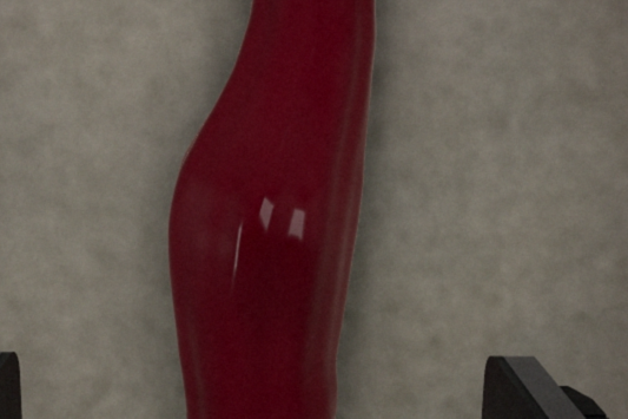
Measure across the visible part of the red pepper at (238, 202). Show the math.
True size ≈ 4.3 cm
Endpoints: (172, 196), (360, 213)
Apparent size = √((360 − 172)² + (213 − 196)²) = 189 px
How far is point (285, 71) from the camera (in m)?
0.188
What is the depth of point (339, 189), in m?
0.195
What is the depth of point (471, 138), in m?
0.217
